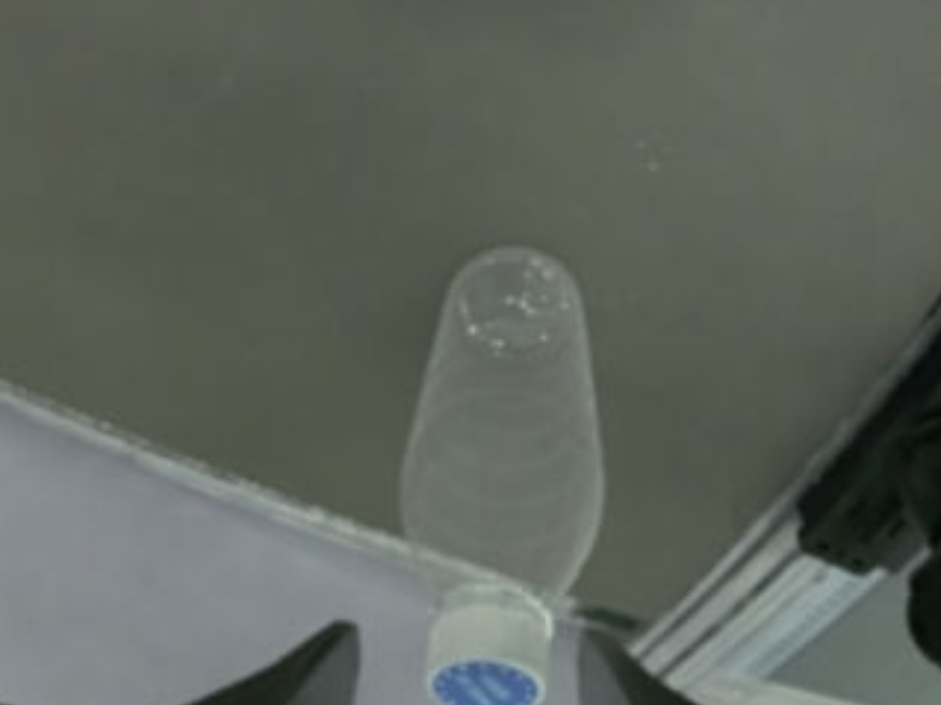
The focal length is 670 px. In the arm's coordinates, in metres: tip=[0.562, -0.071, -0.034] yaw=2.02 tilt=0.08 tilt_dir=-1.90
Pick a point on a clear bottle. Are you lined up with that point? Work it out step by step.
Clear bottle: pixel (523, 405)
Spot straight below the gripper: (485, 469)
Offset right in the image ≈ 0.009 m
Offset up in the image ≈ 0.006 m
Image right, in the arm's axes = (cos(yaw), sin(yaw)) = (cos(2.02), sin(2.02)) = (-0.434, 0.901)
Image up, in the arm's axes = (-sin(yaw), cos(yaw)) = (-0.901, -0.434)
Move = offset right × image right + offset up × image up = 0.009 × (-0.434, 0.901) + 0.006 × (-0.901, -0.434) = (-0.009, 0.006) m
Goal = tip + move = (0.562, -0.071) + (-0.009, 0.006) = (0.553, -0.065) m
Length of the move = √((-0.009)² + 0.006²) = 0.011 m
Lined up (within 0.02 m)? 0.011 < 0.02, so yes
